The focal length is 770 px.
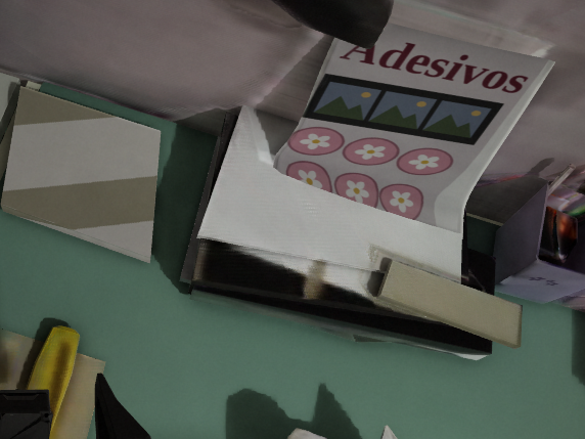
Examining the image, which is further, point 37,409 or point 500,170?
point 500,170

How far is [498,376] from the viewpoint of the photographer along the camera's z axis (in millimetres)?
701

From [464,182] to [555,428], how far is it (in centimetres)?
24.2

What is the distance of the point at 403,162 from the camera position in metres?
0.631

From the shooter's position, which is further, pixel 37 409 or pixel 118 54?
pixel 118 54

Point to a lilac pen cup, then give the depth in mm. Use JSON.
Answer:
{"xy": [525, 278], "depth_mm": 679}

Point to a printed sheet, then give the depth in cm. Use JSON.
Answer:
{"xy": [402, 106], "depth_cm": 58.5}

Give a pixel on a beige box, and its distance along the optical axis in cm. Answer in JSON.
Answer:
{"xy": [466, 315], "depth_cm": 63.5}

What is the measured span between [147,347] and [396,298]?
21.2 centimetres

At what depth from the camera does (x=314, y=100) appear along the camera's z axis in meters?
0.597

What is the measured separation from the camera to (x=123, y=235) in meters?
0.659

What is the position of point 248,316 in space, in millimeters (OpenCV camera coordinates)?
(-39, 85, 674)

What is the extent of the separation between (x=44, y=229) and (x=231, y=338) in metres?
0.188

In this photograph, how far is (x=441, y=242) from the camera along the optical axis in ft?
2.181

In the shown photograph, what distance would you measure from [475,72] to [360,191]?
6.21 inches

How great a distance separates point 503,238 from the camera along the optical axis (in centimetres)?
72.4

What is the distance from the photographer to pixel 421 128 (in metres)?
0.597

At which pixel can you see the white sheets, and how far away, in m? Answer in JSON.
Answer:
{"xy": [348, 239], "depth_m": 0.648}

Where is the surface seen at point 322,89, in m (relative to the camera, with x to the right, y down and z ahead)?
(0.023, -0.099, 0.587)

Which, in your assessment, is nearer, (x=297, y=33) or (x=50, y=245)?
(x=297, y=33)

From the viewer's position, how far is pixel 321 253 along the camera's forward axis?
2.096 feet
